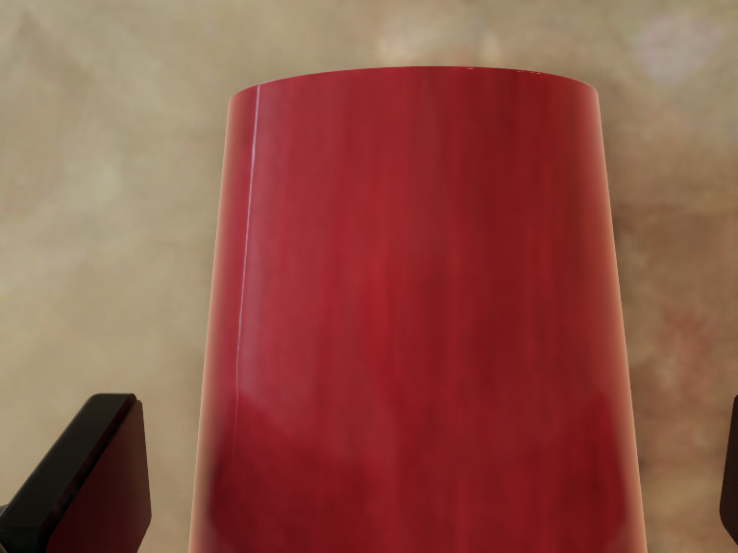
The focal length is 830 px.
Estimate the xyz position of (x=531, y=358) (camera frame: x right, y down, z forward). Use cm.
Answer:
(2.1, 1.0, 10.5)

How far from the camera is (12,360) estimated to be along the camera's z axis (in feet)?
0.619

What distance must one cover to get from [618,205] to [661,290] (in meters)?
0.018

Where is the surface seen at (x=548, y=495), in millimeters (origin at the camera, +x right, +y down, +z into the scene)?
(23, 28, 105)

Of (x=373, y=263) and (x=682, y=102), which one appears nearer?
(x=373, y=263)

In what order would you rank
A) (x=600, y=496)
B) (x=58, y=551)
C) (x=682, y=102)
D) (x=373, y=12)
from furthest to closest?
(x=373, y=12), (x=682, y=102), (x=600, y=496), (x=58, y=551)

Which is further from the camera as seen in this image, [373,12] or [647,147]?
[373,12]

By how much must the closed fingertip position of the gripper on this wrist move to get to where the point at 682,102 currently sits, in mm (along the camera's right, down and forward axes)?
(48, -55, 18)

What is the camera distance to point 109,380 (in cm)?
18.5

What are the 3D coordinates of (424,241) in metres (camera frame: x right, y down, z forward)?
(0.007, -0.004, 0.103)

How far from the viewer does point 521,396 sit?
0.104 metres

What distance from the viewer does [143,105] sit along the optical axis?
18.9 cm

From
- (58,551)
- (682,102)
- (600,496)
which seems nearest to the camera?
(58,551)

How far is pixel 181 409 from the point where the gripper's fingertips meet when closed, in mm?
69

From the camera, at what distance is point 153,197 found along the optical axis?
18.7 centimetres

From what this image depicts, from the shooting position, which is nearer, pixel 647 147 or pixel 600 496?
pixel 600 496

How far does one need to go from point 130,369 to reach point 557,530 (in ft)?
0.364

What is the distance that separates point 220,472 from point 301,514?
0.016 metres

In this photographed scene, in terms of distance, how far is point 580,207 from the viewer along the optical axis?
11.2 centimetres

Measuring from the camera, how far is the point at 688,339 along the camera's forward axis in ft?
0.510

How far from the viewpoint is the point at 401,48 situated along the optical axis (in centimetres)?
17.5

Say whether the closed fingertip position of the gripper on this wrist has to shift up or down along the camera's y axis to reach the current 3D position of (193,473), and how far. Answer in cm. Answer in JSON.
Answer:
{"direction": "down", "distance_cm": 2.1}

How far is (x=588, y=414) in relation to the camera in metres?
0.110

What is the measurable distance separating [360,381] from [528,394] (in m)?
0.021

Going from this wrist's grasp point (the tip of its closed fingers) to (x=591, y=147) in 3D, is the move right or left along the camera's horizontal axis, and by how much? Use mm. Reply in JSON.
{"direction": "right", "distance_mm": 21}

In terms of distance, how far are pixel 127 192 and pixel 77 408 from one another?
0.050 m

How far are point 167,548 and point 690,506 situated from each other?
0.111 metres
